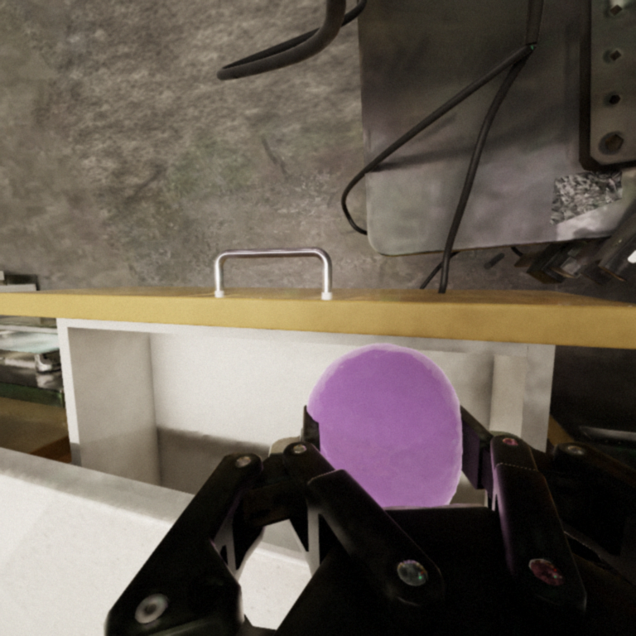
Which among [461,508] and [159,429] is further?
[159,429]

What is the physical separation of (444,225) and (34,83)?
6.184 feet

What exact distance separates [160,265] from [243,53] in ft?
2.51

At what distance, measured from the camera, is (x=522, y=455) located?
107mm

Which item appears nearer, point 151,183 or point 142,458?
point 142,458

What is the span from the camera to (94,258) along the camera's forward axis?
1369 millimetres

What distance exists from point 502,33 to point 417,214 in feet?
0.42

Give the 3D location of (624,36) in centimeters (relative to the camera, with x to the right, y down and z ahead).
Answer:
(18.4, -16.8, 19.9)

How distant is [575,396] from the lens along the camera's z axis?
13.77 inches

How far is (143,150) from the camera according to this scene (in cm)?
122.3

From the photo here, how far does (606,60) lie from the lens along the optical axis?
20.3 cm

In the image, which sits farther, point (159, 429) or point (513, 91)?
point (159, 429)

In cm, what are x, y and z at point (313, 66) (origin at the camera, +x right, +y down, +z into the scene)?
(-1.4, -74.9, 99.0)

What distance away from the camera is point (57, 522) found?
236 mm

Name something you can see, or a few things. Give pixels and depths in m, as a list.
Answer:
- black cord [330,26]: 0.079 m

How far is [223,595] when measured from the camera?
0.07m

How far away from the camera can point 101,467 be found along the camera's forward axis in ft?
1.12

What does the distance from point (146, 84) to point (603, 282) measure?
149.0cm
